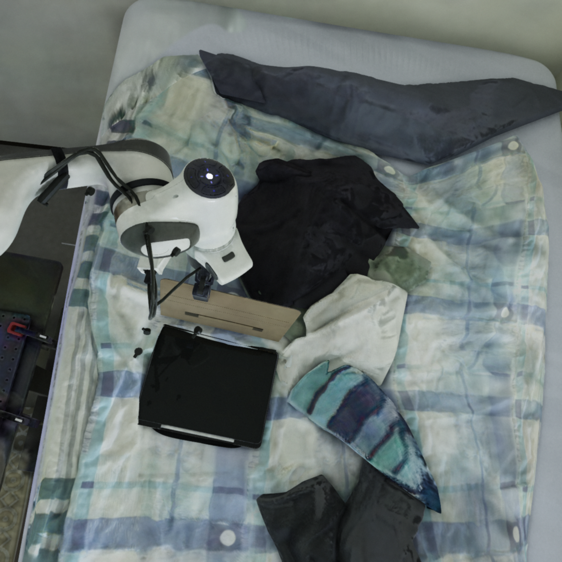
**Depth of the surface at (359, 16) from the viewer?
A) 79 cm
B) 153 cm
C) 297 cm
D) 577 cm**
B

**Let me check the distance from the white cloth at (352, 333) to the surface at (359, 16).
A) 36 cm
B) 59 cm
C) 99 cm
D) 165 cm**
C

**Give me the depth of the dark blue grey clothing at (436, 107).
A) 138 cm
B) 1240 cm
C) 597 cm
D) 287 cm**
A

**The dark blue grey clothing at (436, 107) is how far from the black tablet at (217, 402)?
A) 97 cm
B) 281 cm
C) 165 cm**
A

